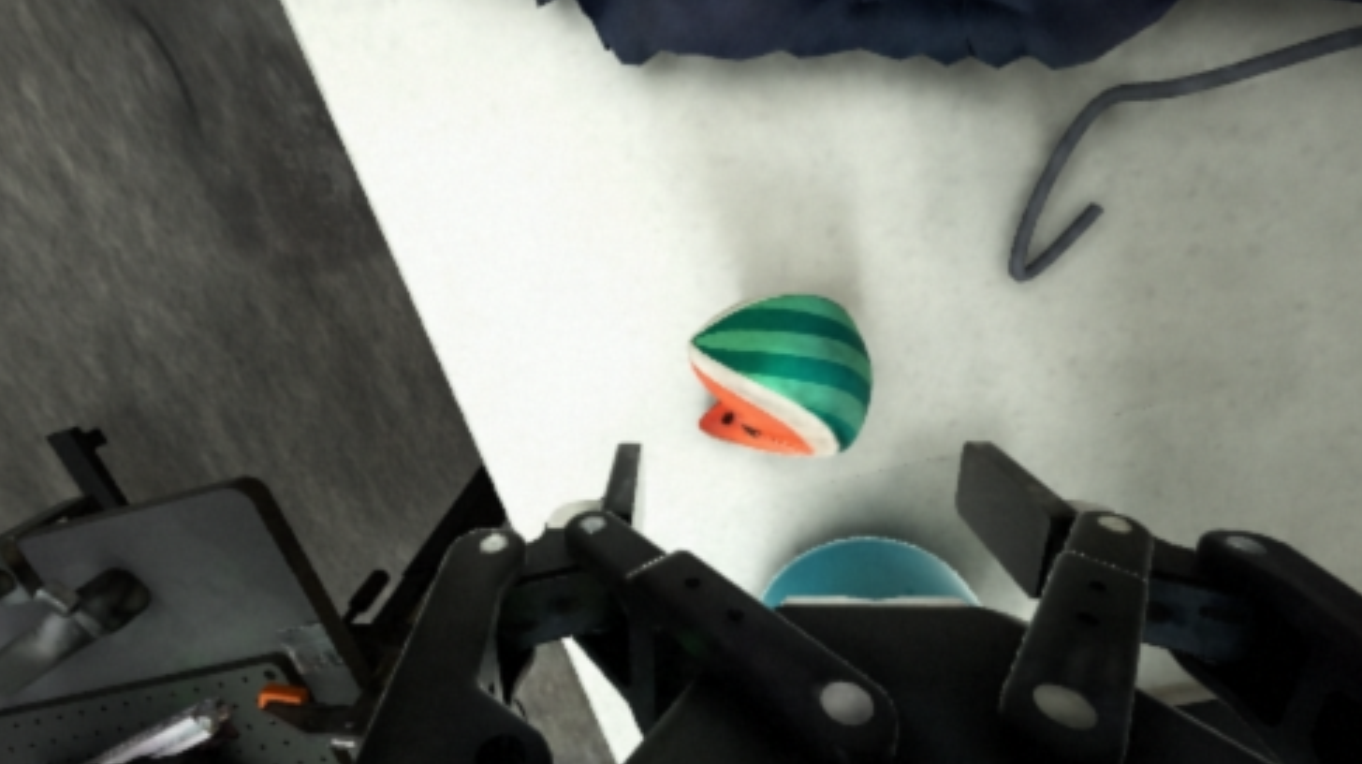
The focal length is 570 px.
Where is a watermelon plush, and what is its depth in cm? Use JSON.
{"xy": [770, 352], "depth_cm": 18.2}
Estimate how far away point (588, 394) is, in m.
0.27
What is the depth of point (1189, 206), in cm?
22.6
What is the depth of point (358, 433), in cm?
127.9
